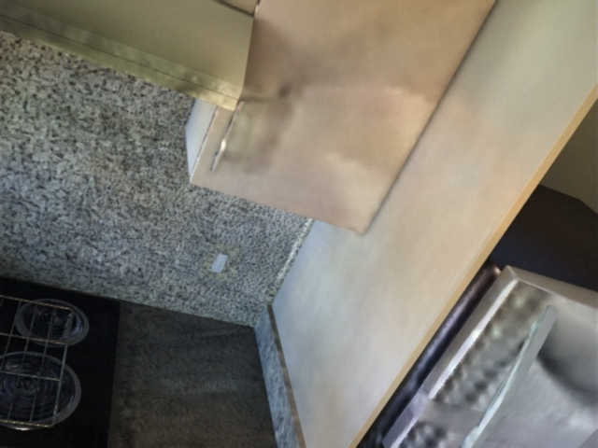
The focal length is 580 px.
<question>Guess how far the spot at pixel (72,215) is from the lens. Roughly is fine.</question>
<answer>1.6 metres</answer>
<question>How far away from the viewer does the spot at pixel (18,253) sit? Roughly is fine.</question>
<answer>1.6 metres</answer>
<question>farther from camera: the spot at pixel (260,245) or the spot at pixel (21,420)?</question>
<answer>the spot at pixel (260,245)</answer>
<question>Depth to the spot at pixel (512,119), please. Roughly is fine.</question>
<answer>1.1 metres</answer>
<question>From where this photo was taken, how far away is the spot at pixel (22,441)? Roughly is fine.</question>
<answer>1.2 metres</answer>
